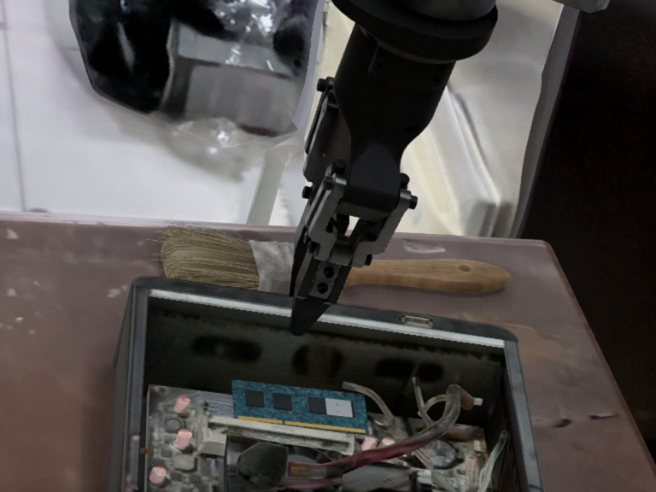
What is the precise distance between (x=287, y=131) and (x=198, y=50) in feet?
0.501

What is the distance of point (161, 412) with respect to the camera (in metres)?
1.060

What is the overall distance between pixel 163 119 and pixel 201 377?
1676mm

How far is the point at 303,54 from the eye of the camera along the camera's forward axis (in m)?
2.809

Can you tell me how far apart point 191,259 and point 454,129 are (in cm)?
94.7

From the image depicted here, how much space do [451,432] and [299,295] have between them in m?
0.115

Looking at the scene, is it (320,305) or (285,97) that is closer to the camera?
(320,305)

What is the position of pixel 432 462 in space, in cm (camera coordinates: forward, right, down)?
(107.3, 5.2, 10.7)

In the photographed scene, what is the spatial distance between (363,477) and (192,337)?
0.119 metres

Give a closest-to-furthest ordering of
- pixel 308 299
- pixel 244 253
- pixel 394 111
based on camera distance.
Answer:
pixel 394 111 → pixel 308 299 → pixel 244 253

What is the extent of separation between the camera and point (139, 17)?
2.762 metres

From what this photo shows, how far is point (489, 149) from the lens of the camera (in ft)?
6.761

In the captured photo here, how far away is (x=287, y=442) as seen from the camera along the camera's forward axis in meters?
1.048

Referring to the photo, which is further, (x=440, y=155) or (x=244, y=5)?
(x=244, y=5)

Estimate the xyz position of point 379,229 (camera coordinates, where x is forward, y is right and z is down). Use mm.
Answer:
(1007, 24, -8)

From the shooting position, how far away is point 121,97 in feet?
9.035

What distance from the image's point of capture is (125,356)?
1029 mm

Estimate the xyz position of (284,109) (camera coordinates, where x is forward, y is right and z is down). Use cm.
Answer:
(273.6, -5.5, -17.2)

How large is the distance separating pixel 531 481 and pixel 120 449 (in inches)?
7.51

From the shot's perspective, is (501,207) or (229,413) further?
(501,207)

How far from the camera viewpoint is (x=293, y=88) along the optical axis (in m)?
2.758

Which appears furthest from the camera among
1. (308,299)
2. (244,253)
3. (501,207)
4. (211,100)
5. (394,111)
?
(211,100)

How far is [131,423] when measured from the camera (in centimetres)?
97.9
